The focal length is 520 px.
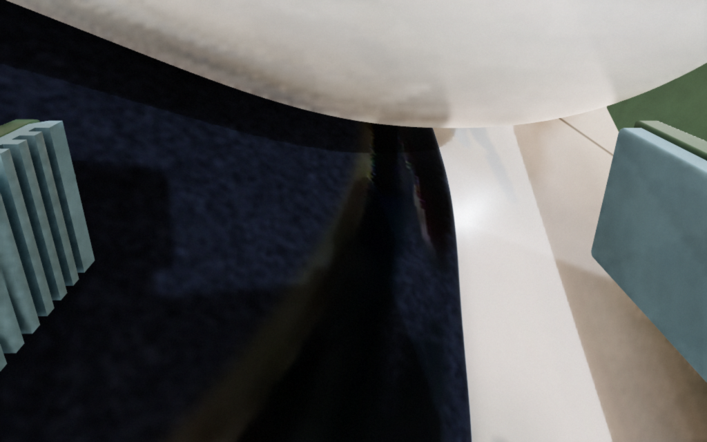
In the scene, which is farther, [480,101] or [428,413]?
[428,413]

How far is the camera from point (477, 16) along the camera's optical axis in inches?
3.21

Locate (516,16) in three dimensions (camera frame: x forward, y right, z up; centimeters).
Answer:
(8.3, 2.6, 3.2)

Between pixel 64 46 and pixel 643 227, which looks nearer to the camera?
pixel 643 227

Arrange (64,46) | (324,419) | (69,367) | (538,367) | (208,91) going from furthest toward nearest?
(538,367) → (208,91) → (64,46) → (324,419) → (69,367)

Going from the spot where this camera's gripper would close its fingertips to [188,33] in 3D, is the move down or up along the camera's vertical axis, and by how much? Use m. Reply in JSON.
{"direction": "up", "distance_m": 0.028}

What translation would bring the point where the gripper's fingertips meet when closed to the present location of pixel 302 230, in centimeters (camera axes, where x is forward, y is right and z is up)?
(6.9, -1.3, -0.7)

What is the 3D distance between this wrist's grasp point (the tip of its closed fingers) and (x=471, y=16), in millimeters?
34

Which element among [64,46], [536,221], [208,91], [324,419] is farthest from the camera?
[536,221]

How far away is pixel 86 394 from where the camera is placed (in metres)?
0.101

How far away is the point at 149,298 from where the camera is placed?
118 mm

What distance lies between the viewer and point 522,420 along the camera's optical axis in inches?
6.61

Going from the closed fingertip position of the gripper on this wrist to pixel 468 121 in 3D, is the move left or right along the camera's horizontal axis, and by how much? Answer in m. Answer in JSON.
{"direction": "right", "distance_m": 0.031}

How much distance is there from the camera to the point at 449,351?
158 mm

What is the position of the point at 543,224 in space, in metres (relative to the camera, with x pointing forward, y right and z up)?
(0.244, 0.089, -0.002)

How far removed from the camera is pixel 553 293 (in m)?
0.217

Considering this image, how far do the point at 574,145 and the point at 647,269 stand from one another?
0.873 ft

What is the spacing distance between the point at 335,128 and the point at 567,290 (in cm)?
12.2

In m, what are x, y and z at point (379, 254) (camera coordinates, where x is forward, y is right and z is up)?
(0.165, 0.008, -0.011)

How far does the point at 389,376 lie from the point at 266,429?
0.039 meters

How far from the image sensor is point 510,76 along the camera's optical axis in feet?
0.330

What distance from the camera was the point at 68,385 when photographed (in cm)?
10.0

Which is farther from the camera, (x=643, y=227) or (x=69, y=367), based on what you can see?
(x=69, y=367)

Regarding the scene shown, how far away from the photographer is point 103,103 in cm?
14.1

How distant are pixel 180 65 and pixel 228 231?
4.5cm

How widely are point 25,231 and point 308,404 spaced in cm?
7.7
